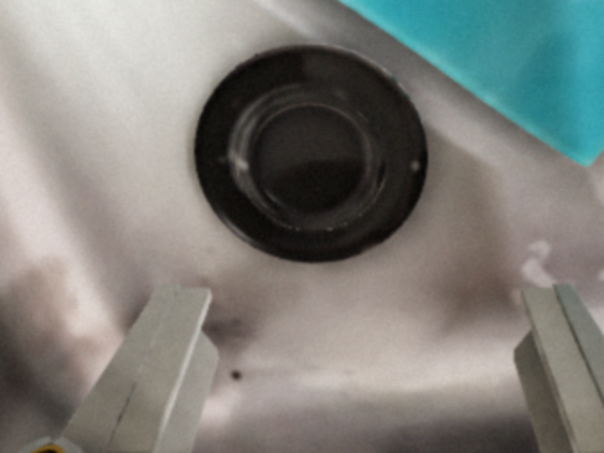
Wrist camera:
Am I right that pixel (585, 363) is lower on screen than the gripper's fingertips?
Yes.

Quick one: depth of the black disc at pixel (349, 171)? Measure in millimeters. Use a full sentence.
The camera sees the black disc at pixel (349, 171) at a depth of 255 mm.

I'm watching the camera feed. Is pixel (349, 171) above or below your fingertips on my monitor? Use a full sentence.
In the camera image, pixel (349, 171) is above the fingertips.

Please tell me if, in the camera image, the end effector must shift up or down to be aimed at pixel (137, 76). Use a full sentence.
Going by the hand-eye camera, the hand must shift toward pixel (137, 76) up.

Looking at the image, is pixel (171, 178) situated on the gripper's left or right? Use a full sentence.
Pixel (171, 178) is positioned to the gripper's left.

